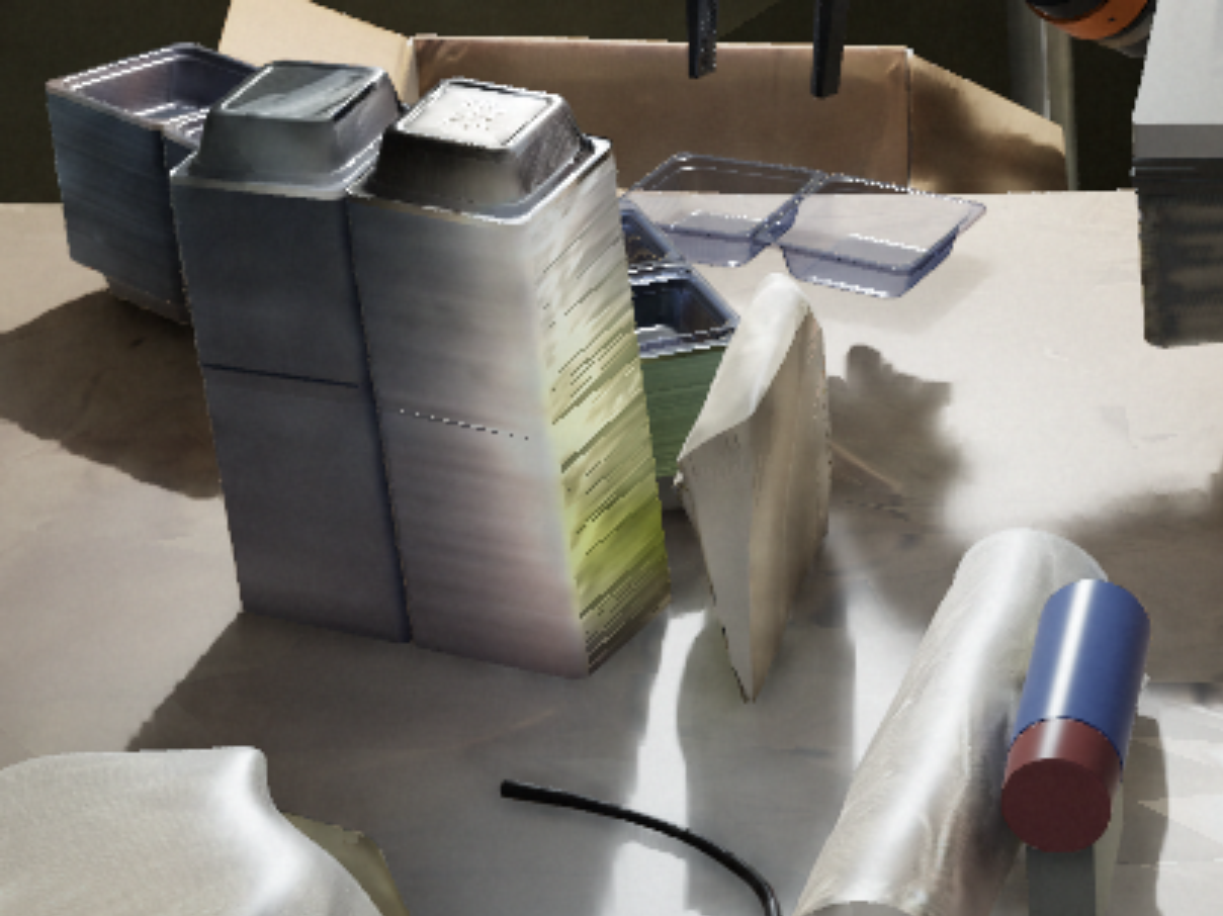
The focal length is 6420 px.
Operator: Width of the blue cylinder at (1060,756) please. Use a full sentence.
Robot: The estimated width of the blue cylinder at (1060,756) is 0.05 metres.
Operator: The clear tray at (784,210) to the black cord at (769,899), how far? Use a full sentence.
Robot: The segment joining the clear tray at (784,210) and the black cord at (769,899) has a length of 0.76 metres.
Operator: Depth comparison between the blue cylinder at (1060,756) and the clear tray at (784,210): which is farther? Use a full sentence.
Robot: Of the blue cylinder at (1060,756) and the clear tray at (784,210), the more distant from the viewpoint is the clear tray.
